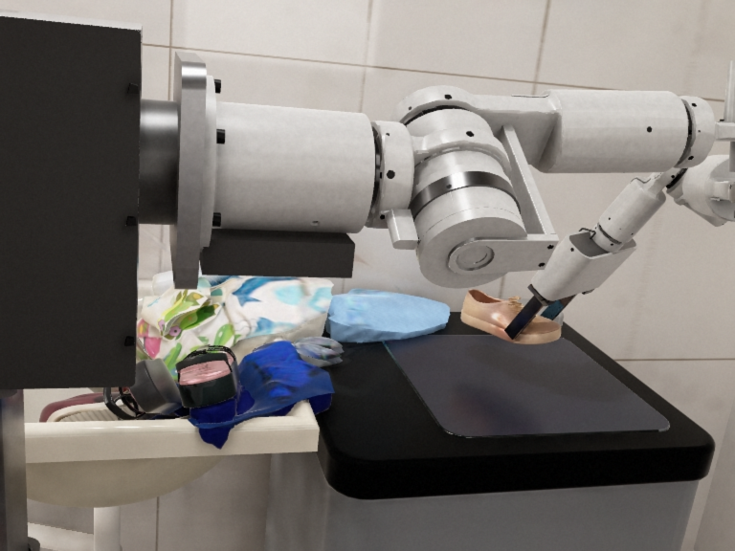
Between the light blue cloth at column 365, row 305 and the royal blue cloth at column 288, row 380, the one that lies farther from the camera is the light blue cloth.
The actual distance between the surface at column 288, row 279 and the light blue cloth at column 365, row 305 is close to 5.4 inches.
Of the surface at column 7, row 158 and the surface at column 77, row 392, the camera is farther from the surface at column 77, row 392.
Between the surface at column 362, row 425 and the surface at column 77, row 4, the one that comes first in depth is the surface at column 362, row 425.
Between the surface at column 82, row 489 and the surface at column 288, row 279, the one closer to the camera is the surface at column 82, row 489.
The camera sees the surface at column 391, row 77 at a depth of 53.2 inches.
The Euclidean distance from the royal blue cloth at column 288, row 380 to the surface at column 362, row 425 measures 4.5 inches.
